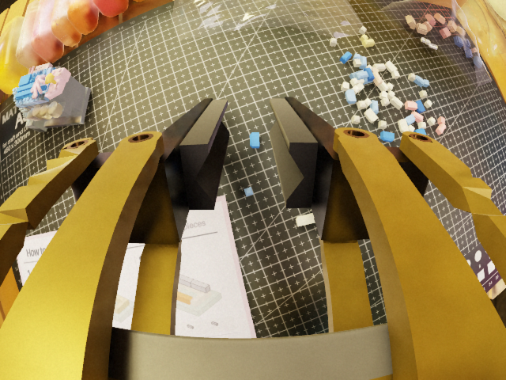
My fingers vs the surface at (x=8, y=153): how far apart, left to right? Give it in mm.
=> Close to 199 millimetres left.
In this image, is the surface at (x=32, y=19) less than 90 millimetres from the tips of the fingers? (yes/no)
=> No
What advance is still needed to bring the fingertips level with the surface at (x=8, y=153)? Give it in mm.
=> It's 15 millimetres.
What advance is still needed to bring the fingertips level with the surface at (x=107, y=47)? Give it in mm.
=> Estimated 58 millimetres.
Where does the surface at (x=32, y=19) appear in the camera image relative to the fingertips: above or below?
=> The surface at (x=32, y=19) appears above the fingertips in the camera image.
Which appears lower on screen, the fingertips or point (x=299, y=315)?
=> In the image, point (x=299, y=315) appears lower than the fingertips.
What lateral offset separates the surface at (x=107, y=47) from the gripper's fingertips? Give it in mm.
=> About 105 millimetres left.
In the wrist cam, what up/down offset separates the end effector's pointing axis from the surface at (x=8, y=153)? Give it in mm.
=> That's 14 millimetres down, gripper frame.
